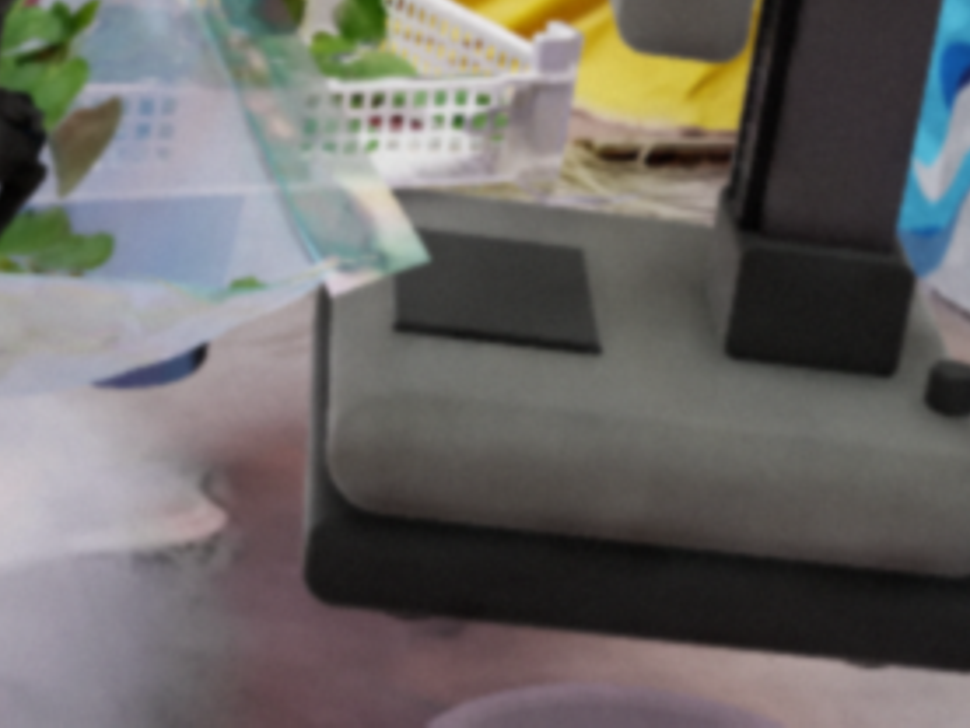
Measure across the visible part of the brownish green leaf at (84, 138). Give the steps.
Physical size ≈ 5.9 cm
Edge pixels: (53, 170), (122, 101)
Size in the image = √((122 − 53)² + (170 − 101)²) = 98 px
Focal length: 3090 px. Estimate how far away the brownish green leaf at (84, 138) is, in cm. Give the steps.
Depth = focal length × physical size ÷ size in the image = 3090 × 5.9 ÷ 98 = 186.0 cm
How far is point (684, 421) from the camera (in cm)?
210.4
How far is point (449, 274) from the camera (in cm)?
227.2
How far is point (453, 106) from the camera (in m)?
2.447
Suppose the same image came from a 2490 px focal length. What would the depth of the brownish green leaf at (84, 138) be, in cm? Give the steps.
Depth = focal length × physical size ÷ size in the image = 2490 × 5.9 ÷ 98 = 149.9 cm
